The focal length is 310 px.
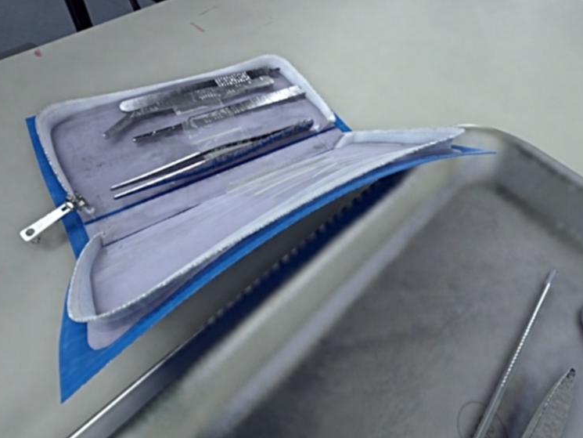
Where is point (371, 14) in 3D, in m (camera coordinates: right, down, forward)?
(0.081, -0.208, 0.304)

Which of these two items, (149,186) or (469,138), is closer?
(149,186)

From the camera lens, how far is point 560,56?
32.3cm

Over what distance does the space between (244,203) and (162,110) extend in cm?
10.5

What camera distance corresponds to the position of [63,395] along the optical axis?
0.069 m

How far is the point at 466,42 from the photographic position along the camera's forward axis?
0.304 meters

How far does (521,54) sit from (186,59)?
0.328 metres

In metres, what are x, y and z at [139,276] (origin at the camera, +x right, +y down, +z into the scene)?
(-0.047, 0.017, 0.098)

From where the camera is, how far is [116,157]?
0.163m

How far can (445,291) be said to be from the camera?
15.6 centimetres

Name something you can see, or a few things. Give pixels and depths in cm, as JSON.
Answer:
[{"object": "straight tweezers", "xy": [188, 165], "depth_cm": 16.5}, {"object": "dissecting needle", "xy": [509, 373], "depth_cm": 13.7}, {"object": "surgical instrument pack", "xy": [114, 289], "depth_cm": 9.8}]

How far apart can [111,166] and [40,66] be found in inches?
4.00

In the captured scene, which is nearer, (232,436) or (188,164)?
(232,436)

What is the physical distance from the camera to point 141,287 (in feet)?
0.300

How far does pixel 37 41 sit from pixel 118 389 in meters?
1.777

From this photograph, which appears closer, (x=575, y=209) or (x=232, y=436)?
(x=232, y=436)

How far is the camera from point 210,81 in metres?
0.203

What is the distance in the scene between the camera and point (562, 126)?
0.252 meters
